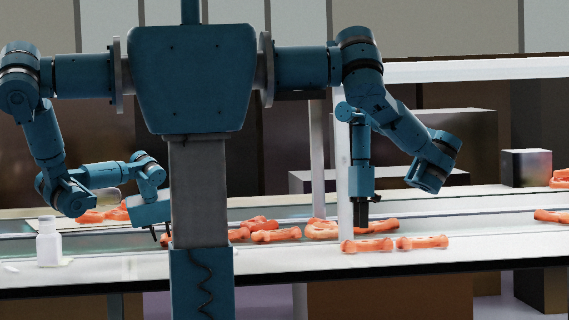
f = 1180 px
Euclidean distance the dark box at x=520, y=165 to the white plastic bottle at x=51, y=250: 7 feet
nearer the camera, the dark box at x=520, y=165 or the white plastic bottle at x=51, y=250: The white plastic bottle
